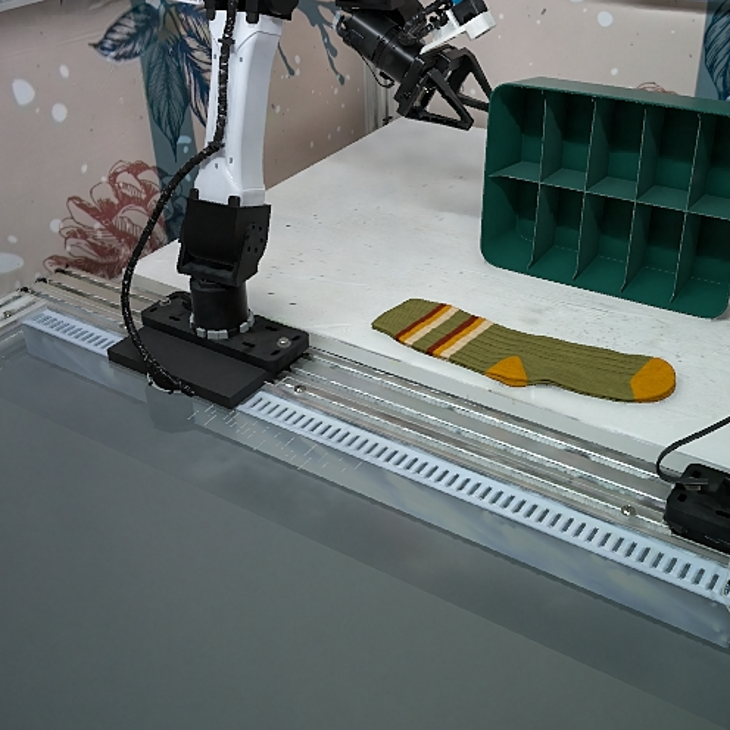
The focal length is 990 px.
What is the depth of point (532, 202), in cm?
128.5
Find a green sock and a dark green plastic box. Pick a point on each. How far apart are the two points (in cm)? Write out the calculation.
Green sock: pixel (456, 339), depth: about 109.0 cm
Dark green plastic box: pixel (629, 196), depth: about 114.7 cm
Difference in the image plane: about 26.3 cm
Depth difference = 114.7 - 109.0 = 5.7 cm
Distance = sqrt(difference in the image plane^2 + depth difference^2) = sqrt(26.3^2 + 5.7^2) = 26.9 cm
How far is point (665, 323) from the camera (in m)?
1.114
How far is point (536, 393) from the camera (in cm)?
100.5
